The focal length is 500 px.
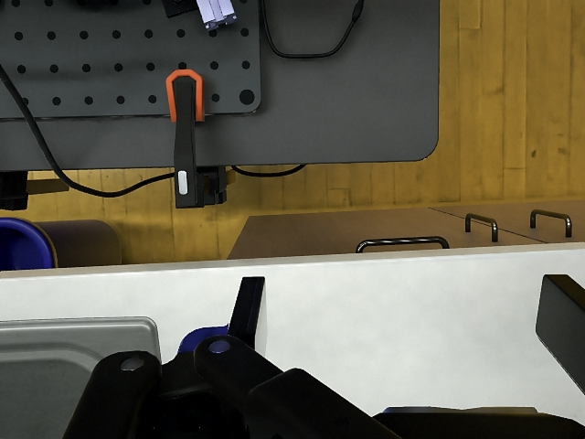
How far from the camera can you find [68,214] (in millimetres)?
1305

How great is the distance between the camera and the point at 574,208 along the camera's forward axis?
3.521 ft

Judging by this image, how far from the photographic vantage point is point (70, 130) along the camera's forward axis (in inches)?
16.53

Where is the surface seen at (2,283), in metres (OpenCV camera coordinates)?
(-0.262, 0.057, 0.454)

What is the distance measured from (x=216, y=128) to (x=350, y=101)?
0.379 ft

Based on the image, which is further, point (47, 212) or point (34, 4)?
point (47, 212)

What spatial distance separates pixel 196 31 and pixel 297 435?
14.81 inches

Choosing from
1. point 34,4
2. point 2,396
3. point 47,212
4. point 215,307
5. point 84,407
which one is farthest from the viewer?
point 47,212

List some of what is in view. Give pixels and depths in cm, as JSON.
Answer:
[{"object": "drawer", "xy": [423, 240], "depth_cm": 58.0}]

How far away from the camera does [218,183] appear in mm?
470

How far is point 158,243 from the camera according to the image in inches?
52.00

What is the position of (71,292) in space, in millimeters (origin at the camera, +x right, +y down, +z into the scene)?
(-200, 66, 457)

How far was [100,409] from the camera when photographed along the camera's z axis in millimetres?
94

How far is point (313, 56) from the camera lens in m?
0.412

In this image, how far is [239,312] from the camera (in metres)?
0.134

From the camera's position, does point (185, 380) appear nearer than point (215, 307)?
Yes

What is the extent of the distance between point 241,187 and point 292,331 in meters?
0.874

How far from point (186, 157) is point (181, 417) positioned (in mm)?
292
